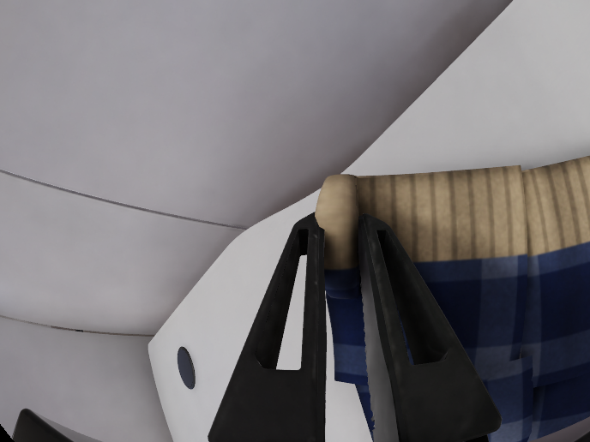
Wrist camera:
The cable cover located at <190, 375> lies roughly 13in from the fingertips.
